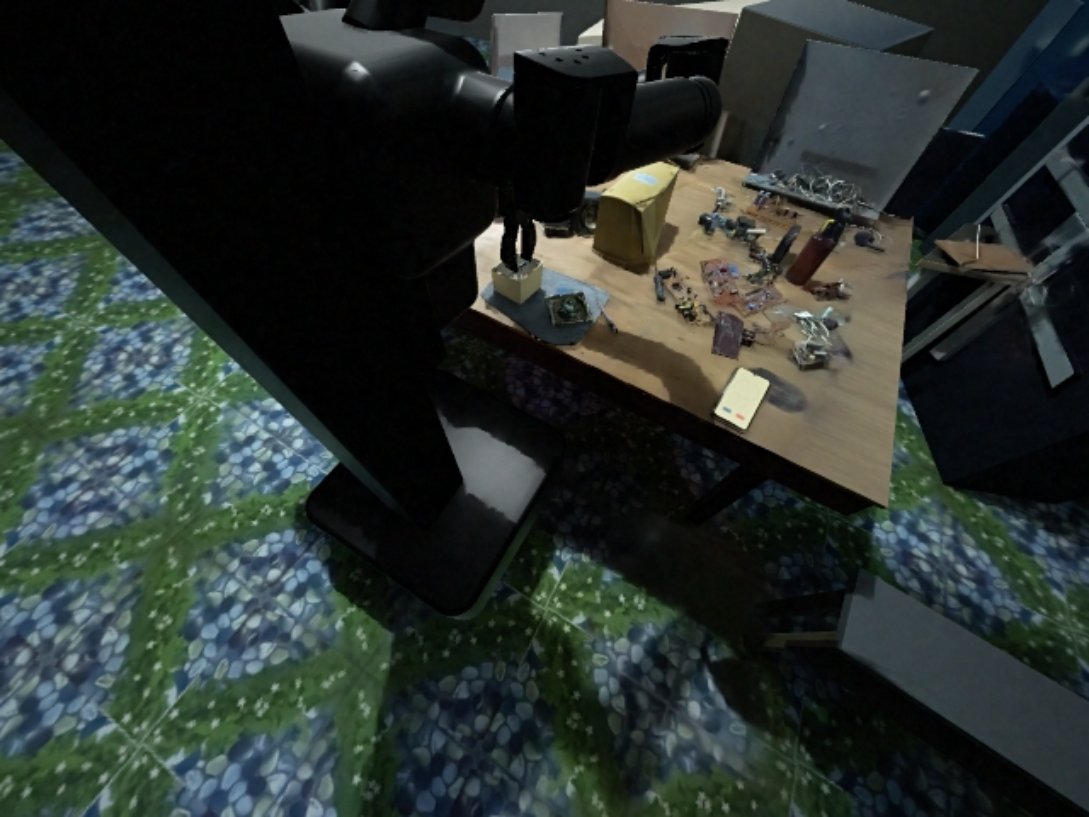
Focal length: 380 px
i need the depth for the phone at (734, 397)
32.0 in, roughly.

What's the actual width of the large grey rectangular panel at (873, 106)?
Looks like 16.6 in.

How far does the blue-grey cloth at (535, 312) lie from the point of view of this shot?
The camera is 36.6 in from the blue-grey cloth at (535, 312).

